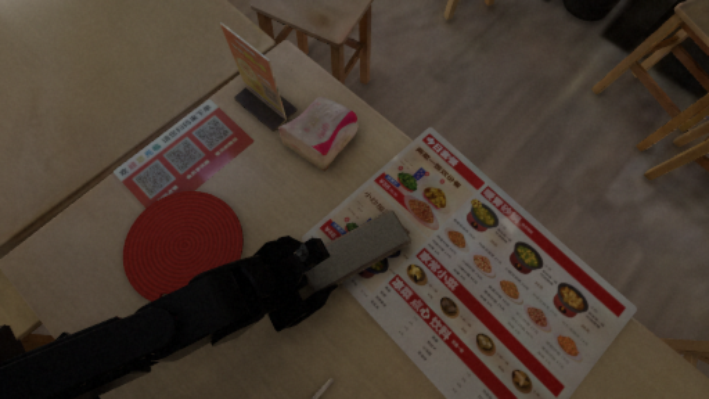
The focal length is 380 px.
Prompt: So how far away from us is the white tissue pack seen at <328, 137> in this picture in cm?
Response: Relative to the camera, the white tissue pack seen at <328, 137> sits at a depth of 60.2 centimetres.

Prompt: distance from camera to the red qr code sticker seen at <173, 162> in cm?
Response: The red qr code sticker seen at <173, 162> has a depth from the camera of 63.3 centimetres.

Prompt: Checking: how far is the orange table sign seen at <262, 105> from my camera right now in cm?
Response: The orange table sign seen at <262, 105> lies at roughly 67.0 centimetres from the camera.

